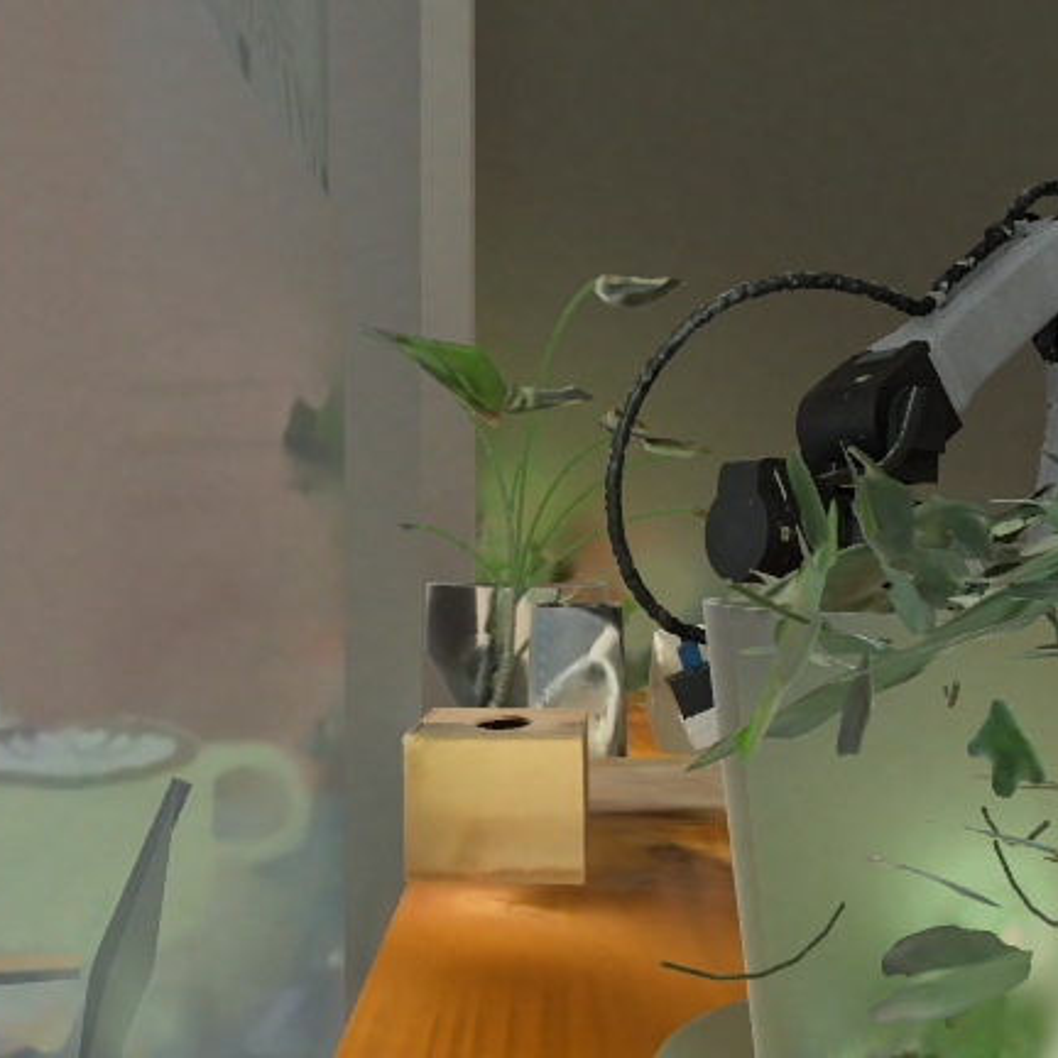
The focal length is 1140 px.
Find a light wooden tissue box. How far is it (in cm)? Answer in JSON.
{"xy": [510, 809], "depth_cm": 70.7}
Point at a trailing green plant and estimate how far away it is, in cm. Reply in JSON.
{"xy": [1039, 819], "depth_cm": 30.9}
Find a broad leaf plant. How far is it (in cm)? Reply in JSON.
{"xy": [488, 633], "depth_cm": 126.4}
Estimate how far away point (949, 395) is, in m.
0.688
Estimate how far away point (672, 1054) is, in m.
0.418
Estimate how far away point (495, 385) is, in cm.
123.9
